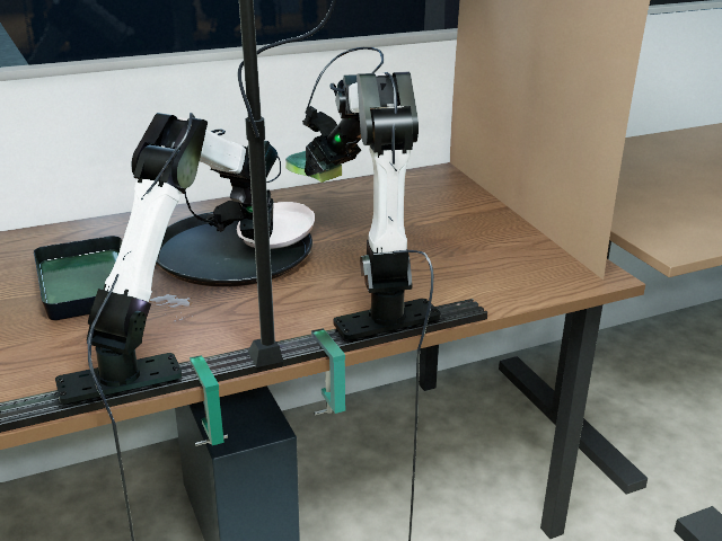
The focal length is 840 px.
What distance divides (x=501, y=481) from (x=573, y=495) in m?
0.196

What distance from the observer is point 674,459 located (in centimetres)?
241.8

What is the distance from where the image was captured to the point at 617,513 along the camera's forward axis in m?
2.225

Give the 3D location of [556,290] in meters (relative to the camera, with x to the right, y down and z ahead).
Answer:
(0.414, 0.042, 1.775)

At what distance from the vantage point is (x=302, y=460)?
2395 mm

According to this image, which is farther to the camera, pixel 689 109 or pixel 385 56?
pixel 689 109

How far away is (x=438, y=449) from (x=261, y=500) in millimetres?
724

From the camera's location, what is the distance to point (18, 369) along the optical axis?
1497mm

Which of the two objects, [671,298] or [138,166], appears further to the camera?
[671,298]

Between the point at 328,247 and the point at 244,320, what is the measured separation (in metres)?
0.362

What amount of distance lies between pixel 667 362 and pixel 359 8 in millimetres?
1599

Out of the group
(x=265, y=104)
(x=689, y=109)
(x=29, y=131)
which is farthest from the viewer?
(x=689, y=109)

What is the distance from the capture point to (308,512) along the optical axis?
221.5 cm

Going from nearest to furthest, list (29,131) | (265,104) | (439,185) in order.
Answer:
(29,131) < (265,104) < (439,185)

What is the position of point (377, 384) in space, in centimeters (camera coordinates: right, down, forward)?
(5.3, 37.0, 271.1)

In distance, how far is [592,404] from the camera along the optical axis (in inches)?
104.14

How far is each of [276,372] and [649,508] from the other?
4.148 ft

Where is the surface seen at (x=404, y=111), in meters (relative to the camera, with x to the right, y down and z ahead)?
(0.074, -0.270, 1.422)

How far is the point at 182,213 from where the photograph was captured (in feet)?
6.887

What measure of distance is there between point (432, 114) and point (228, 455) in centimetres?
111.3

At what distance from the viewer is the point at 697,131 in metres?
2.717

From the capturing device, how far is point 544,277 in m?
1.823

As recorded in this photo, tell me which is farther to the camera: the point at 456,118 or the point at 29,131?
the point at 456,118
